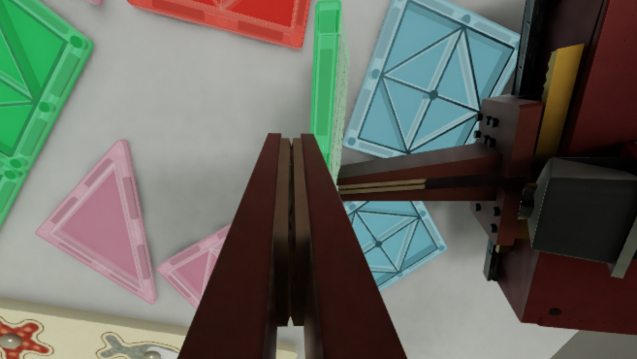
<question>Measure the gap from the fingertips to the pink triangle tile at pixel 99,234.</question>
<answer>approx. 13.1 cm</answer>
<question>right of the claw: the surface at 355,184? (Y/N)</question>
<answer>Y</answer>
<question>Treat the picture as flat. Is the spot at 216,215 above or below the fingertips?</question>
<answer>below</answer>
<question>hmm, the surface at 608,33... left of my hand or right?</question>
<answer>right</answer>
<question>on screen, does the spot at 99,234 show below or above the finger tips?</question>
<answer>below</answer>
